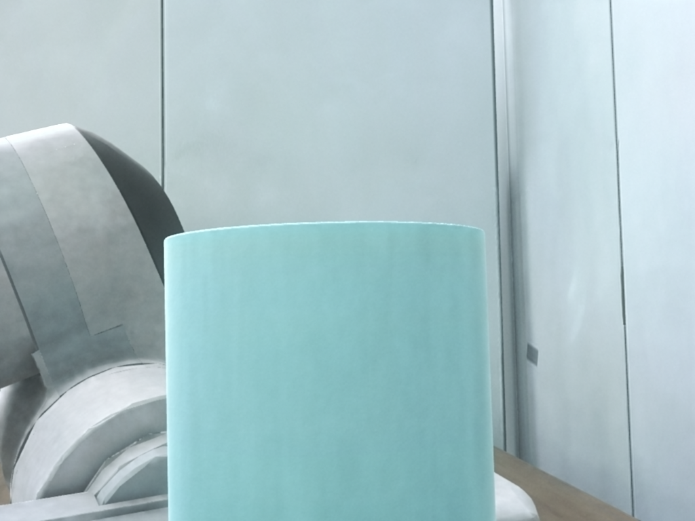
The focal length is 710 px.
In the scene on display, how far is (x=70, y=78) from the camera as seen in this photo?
79.3cm

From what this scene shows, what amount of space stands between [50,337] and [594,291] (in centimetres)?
57.9

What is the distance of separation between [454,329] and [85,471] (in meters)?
0.15

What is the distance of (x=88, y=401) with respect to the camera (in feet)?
0.79

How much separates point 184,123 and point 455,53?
34.2 cm

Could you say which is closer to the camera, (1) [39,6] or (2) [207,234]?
(2) [207,234]

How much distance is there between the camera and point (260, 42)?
0.83m

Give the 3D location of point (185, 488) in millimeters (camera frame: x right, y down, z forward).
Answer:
(-28, 39, 122)

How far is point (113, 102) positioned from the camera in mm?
800

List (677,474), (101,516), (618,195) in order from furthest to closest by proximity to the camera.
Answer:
(618,195), (677,474), (101,516)

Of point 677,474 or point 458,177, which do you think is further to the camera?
point 458,177

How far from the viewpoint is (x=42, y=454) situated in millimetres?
231

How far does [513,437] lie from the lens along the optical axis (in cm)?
91.1

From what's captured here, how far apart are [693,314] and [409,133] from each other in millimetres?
403

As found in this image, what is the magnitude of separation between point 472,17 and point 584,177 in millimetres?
280

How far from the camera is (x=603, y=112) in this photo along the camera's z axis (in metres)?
0.70

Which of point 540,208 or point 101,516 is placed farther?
point 540,208

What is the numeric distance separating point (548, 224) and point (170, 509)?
735 mm

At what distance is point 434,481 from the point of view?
115 millimetres

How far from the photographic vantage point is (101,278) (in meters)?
0.27

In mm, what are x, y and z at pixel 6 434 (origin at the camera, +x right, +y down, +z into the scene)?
(-139, 71, 288)

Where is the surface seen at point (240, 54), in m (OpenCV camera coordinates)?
(-0.125, -0.241, 0.830)

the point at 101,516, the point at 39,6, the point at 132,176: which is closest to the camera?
the point at 101,516
